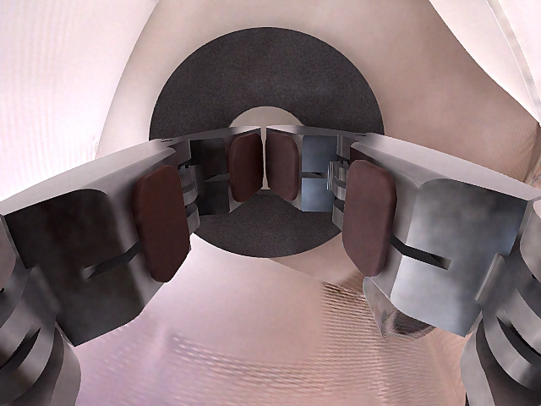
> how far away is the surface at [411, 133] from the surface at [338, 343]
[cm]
15.8
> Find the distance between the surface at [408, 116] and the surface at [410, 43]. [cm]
5.2
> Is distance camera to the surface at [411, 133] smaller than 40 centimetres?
Yep.
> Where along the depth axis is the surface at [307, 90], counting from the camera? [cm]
13.2
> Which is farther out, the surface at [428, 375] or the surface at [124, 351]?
surface at [428, 375]
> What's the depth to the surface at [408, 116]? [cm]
14.7
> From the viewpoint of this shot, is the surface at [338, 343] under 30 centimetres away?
Yep.
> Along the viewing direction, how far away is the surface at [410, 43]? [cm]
12.7
